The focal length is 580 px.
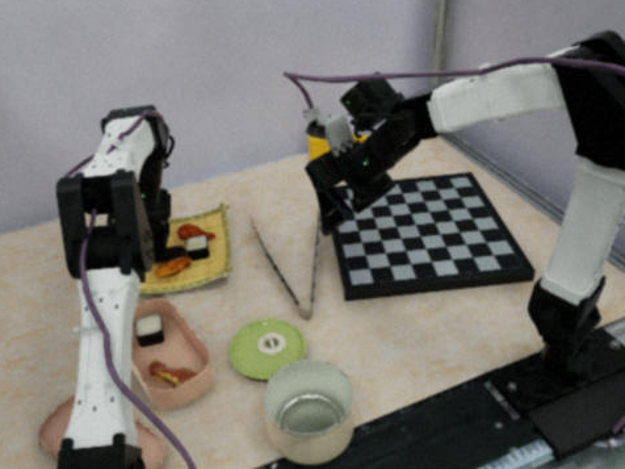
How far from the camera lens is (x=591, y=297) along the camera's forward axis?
734 millimetres

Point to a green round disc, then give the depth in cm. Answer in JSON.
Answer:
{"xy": [256, 347], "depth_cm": 89.5}

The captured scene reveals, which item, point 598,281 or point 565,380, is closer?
point 598,281

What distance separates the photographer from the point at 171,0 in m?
1.098

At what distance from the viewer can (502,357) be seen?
0.872 meters

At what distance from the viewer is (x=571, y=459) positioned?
31.47 inches

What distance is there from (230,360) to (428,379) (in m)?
0.289

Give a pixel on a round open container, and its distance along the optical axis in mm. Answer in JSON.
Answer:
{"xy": [321, 401], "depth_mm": 815}

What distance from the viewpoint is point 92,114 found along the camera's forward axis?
3.796 feet

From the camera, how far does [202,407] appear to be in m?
0.825

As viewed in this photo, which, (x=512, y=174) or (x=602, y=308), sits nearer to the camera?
(x=602, y=308)

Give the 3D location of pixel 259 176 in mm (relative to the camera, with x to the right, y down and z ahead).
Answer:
(-121, -131, 1307)

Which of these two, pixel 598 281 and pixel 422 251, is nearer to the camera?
pixel 598 281

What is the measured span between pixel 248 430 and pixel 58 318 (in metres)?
0.409

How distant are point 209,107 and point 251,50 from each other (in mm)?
152

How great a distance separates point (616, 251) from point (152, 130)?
2.752 ft

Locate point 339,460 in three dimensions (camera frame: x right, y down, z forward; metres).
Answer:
(0.033, 0.285, 0.753)

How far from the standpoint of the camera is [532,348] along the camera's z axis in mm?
883

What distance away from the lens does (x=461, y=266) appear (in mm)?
1002
